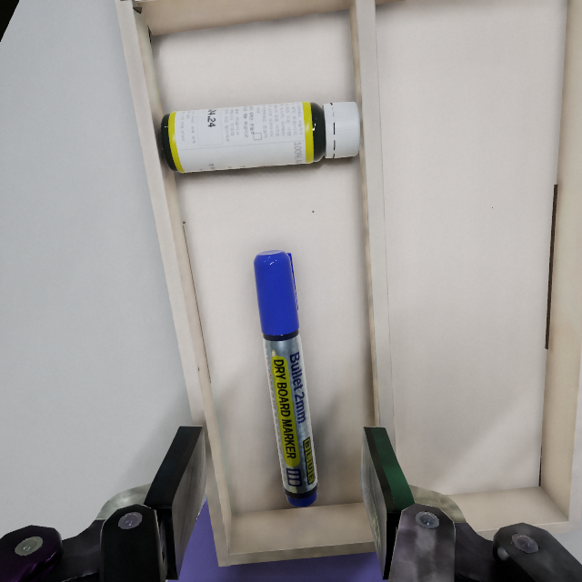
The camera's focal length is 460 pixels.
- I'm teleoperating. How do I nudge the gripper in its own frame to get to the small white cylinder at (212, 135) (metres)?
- Left 0.028 metres; up 0.101 metres; forward 0.057 metres.
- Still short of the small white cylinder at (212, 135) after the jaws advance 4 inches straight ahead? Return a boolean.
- False
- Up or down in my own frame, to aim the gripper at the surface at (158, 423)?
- Down.
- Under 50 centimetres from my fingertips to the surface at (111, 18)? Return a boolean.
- True
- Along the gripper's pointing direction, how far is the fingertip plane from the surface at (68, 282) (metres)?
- 0.084 metres.
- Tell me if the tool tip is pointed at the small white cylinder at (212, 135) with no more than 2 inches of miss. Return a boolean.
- False
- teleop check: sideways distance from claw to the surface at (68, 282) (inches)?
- Left 4.1 inches.
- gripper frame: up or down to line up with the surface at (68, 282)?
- Up.
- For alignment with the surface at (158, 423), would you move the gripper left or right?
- Left.
